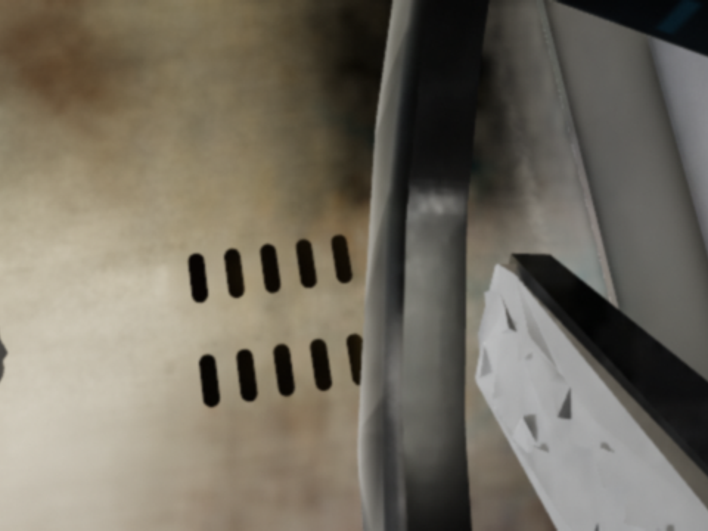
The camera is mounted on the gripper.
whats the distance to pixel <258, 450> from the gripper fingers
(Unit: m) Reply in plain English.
The separation between the fingertips and pixel <258, 450> measures 0.246 metres.
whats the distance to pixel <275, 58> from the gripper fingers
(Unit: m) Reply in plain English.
The separation between the fingertips and pixel <275, 58> measures 0.297 metres.
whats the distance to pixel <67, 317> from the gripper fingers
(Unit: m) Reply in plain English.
The separation between the fingertips and pixel <67, 317> measures 0.263 metres.
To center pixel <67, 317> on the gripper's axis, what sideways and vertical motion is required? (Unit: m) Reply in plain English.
Aligning the claw with pixel <67, 317> in the end effector's frame takes 0.090 metres to the left and 0.115 metres down.
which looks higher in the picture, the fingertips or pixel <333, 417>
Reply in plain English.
The fingertips are higher in the picture.
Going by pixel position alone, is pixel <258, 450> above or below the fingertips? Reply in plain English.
Pixel <258, 450> appears below the fingertips in the frame.
